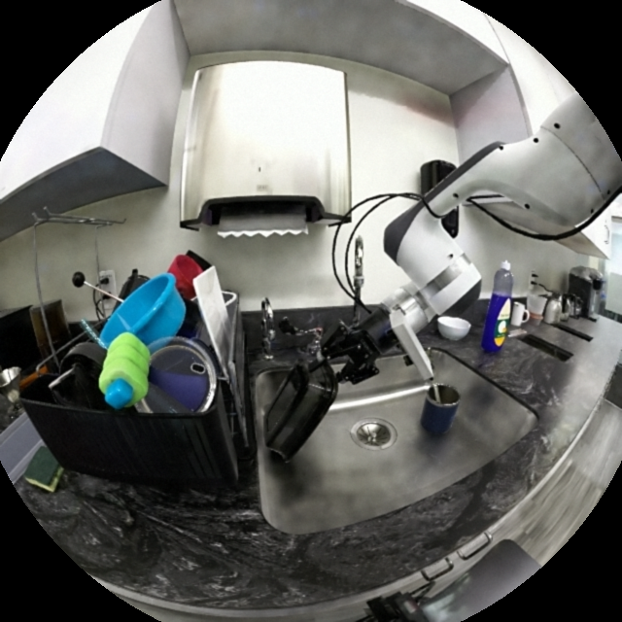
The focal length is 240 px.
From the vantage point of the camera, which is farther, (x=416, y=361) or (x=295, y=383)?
(x=295, y=383)

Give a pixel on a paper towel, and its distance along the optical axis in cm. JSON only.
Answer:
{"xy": [266, 223], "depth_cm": 44.6}

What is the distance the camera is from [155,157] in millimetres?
382

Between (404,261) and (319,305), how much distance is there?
36.6 cm

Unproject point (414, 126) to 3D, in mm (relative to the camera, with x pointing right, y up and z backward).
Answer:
(345, 615, -573)

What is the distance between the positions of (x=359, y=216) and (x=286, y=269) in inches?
10.06

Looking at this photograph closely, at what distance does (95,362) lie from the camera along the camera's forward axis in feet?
0.48

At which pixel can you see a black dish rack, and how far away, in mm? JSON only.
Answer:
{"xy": [104, 447], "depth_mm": 142}

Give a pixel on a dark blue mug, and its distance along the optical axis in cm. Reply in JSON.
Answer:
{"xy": [437, 415], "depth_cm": 46.0}

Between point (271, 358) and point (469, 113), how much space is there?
1.06m

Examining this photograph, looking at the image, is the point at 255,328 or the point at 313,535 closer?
the point at 313,535

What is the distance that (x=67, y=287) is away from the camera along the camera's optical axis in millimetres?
473

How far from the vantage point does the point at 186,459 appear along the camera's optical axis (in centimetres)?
16.8

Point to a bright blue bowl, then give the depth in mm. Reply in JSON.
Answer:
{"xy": [126, 334], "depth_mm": 155}

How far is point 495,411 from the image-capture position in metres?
0.42

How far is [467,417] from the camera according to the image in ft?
1.63

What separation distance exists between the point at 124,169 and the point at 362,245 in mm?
517

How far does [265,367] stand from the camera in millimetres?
543

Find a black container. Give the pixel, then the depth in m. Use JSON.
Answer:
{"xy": [288, 422], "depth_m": 0.401}

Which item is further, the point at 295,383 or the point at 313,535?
the point at 295,383

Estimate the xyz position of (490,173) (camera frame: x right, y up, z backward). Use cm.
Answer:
(19.7, 15.1, -17.8)

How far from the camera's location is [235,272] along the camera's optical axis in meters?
0.60
